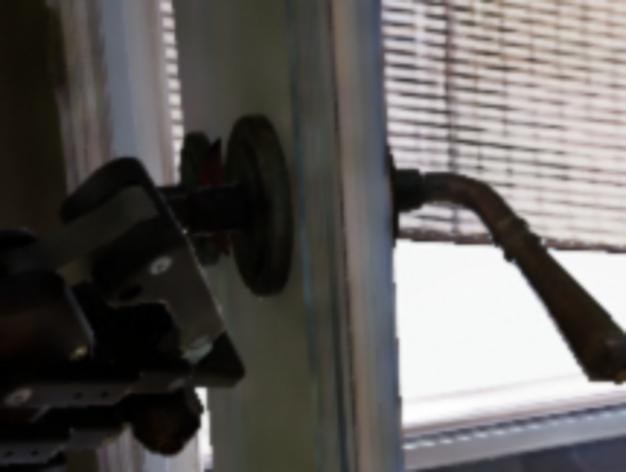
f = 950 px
How far is the spot at pixel (289, 91) from me, looking through this camera?
around 0.317 meters
How much is the distance from the spot at pixel (278, 324) to the spot at pixel (260, 48)?
around 0.101 meters
How far is the spot at pixel (144, 225) from me, looking through this camera?
around 0.204 meters
Depth difference? the spot at pixel (18, 126) vs. the spot at pixel (59, 368).
around 0.937 meters
